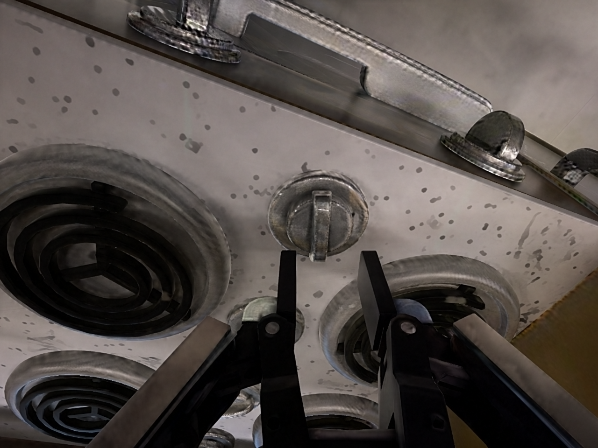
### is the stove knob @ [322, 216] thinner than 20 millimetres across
Nope

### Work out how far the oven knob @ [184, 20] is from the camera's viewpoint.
Roughly 151 millimetres

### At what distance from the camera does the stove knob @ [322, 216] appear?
Roughly 155 millimetres

